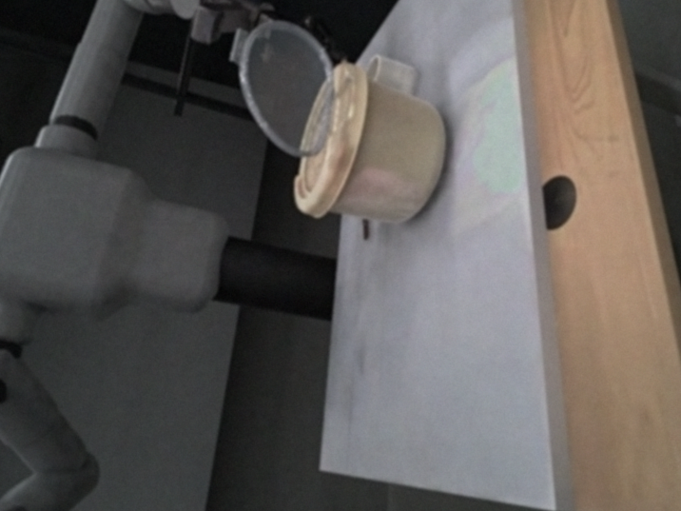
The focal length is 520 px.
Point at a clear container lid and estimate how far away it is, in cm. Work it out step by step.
Pixel: (288, 97)
Endpoints: (273, 21), (349, 173)
Apparent span = √((349 − 273)² + (173 − 21)²) = 170 px
Physical span ≈ 19.0 cm
Depth = focal length × physical span / apparent span = 520 × 19.0 / 170 = 58.1 cm
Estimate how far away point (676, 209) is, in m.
1.078
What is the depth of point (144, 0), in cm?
94.1
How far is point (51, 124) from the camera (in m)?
0.959
